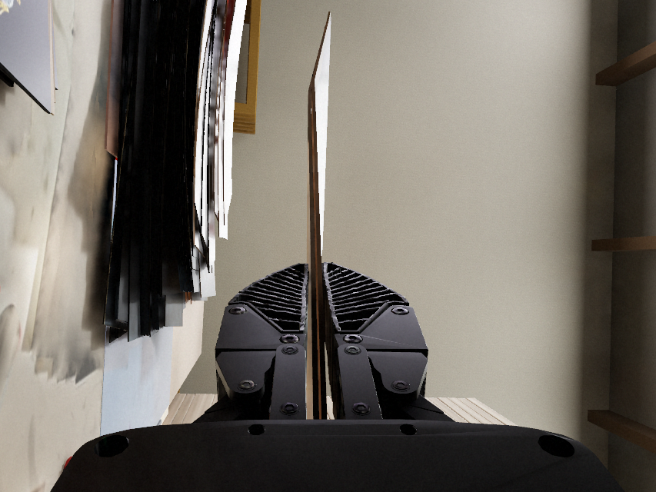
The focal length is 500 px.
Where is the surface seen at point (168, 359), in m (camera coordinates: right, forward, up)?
(-0.389, 1.192, -0.277)

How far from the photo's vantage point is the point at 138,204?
692mm

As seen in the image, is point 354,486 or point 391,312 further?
point 391,312

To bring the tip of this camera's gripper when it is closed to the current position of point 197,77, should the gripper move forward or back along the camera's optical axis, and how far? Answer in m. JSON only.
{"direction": "forward", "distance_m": 0.487}

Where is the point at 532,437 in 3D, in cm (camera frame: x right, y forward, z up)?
(3.2, 8.0, -3.0)

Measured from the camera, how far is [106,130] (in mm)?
635

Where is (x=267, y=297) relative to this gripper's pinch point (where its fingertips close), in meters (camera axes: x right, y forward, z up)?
(-0.015, -0.038, 0.001)

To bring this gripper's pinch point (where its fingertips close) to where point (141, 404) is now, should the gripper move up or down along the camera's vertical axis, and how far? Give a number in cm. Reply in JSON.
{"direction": "down", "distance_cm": 28.1}

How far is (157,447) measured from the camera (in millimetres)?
75

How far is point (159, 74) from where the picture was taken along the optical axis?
705mm

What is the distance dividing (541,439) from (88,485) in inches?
2.70

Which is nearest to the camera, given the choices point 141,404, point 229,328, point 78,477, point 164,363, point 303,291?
point 78,477

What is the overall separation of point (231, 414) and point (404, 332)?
2.21 inches

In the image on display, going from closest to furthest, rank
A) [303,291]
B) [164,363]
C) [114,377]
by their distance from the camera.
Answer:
[303,291] < [114,377] < [164,363]

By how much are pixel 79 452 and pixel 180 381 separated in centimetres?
145.4

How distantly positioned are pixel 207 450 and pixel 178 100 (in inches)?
27.27

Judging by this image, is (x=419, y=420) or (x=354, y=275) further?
(x=354, y=275)

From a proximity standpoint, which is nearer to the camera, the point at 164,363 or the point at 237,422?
the point at 237,422

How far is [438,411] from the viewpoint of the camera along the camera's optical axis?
0.376 ft

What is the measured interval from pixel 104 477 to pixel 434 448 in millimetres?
49

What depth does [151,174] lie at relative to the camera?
27.68 inches

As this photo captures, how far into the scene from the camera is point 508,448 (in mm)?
78

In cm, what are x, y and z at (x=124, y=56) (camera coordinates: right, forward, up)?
(-28.0, 66.6, 26.0)

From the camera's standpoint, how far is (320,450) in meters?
0.076

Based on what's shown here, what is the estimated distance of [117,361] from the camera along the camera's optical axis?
736 mm

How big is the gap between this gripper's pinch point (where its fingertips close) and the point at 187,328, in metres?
1.405
